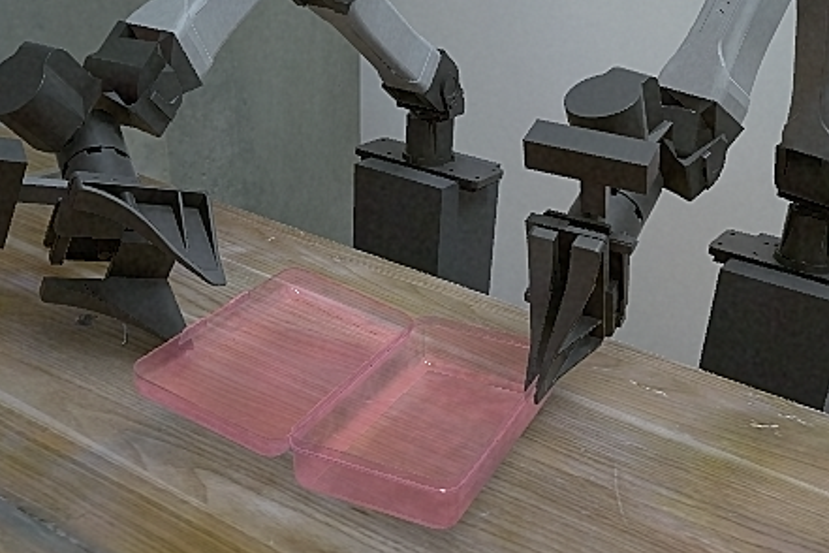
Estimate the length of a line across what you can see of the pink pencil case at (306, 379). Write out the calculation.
Real size: about 26.1 cm
Opposite edges: (173, 338), (514, 443)
Apparent size = sqrt((514 - 173)^2 + (443 - 338)^2) = 357 px
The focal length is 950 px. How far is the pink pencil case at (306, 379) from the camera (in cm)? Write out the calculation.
Depth = focal length * real size / apparent size = 950 * 26.1 / 357 = 69.5 cm
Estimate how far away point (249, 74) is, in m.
1.65
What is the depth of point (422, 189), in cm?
120.0
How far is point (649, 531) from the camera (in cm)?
61.7
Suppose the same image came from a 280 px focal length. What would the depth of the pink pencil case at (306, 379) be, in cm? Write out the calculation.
Depth = focal length * real size / apparent size = 280 * 26.1 / 357 = 20.5 cm
